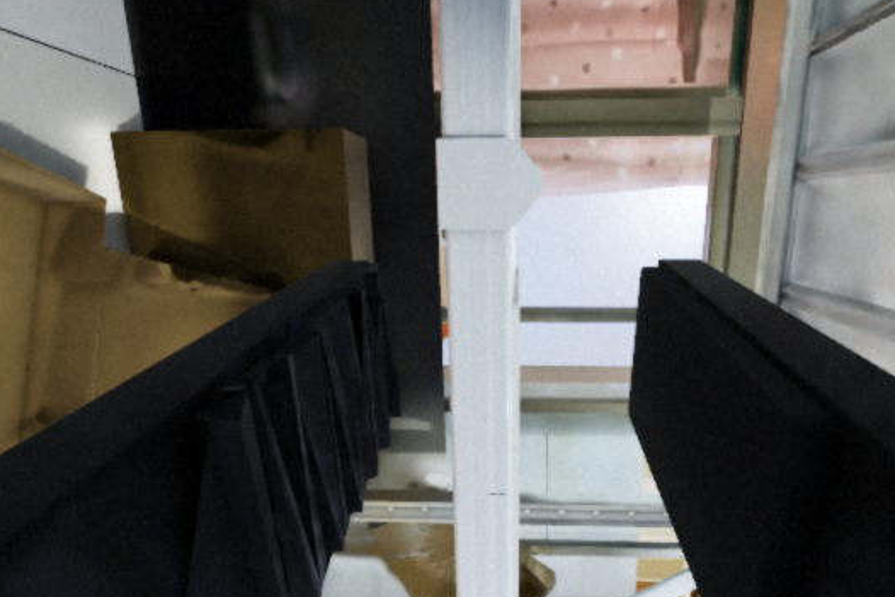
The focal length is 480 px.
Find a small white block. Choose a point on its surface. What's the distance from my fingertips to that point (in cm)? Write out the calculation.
Where the fingertips would meet: pixel (512, 344), depth ≈ 8.2 cm
Small white block: pixel (475, 199), depth ≈ 33.2 cm
Ahead = object depth − fingertip depth = 33.2 − 8.2 = 25.0 cm
Right of the fingertips ≈ -1.9 cm
Down from the fingertips ≈ -8.7 cm
Distance = √(ahead² + right² + down²) = √(25.0² + (-1.9)² + (-8.7)²) = 26.5 cm
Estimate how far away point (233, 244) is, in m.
0.737
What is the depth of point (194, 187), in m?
0.721
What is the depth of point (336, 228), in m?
0.726
